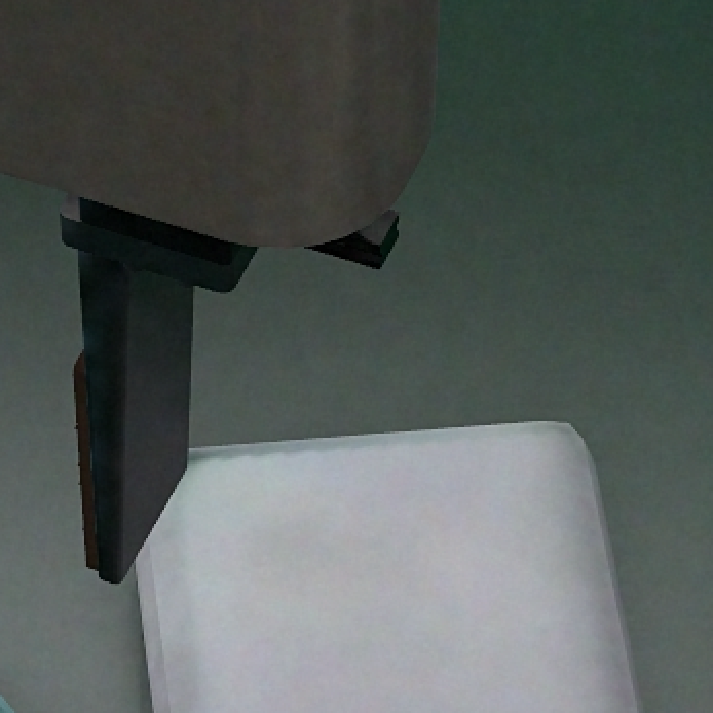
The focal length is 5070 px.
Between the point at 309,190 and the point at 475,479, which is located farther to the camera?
the point at 475,479

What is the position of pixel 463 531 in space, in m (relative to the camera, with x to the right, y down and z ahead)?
(0.018, 0.029, 0.830)

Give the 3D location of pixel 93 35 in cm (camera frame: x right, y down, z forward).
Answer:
(-3.5, -4.3, 68.3)

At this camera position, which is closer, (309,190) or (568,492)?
(309,190)

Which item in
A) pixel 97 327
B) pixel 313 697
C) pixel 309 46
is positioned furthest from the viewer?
pixel 313 697

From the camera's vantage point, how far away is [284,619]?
818 millimetres

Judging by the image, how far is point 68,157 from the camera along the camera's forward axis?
0.704 m

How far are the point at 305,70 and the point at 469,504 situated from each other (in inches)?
6.73

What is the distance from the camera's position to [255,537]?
829 mm

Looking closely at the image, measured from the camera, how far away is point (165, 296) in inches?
29.81

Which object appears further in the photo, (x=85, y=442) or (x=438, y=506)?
(x=438, y=506)

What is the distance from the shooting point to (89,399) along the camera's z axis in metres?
0.757

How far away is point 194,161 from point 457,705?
0.144 m

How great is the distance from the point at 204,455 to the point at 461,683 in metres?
0.064

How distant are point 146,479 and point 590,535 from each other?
0.285ft

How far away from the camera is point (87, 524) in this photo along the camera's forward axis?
0.781 metres

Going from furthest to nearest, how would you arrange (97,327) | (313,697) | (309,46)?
1. (313,697)
2. (97,327)
3. (309,46)

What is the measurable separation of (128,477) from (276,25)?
0.121 meters

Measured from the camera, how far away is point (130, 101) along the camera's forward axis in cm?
69.0

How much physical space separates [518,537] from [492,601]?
0.014 meters

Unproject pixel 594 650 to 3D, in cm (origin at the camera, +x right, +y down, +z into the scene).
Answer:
(3.8, 4.7, 81.4)

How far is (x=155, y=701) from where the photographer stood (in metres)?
0.818

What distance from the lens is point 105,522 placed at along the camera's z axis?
0.778m
